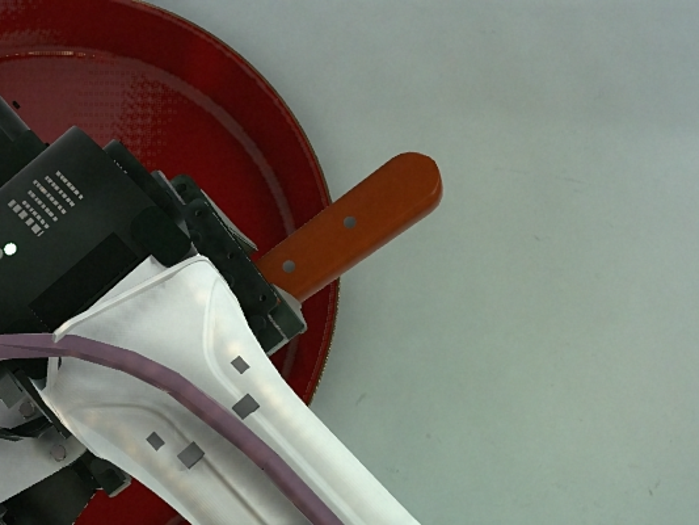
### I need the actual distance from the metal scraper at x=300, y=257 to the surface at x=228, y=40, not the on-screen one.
0.24 m

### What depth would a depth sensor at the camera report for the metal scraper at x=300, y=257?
1.12 m

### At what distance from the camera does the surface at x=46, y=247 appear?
0.84 m

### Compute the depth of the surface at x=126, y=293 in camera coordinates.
0.82 m

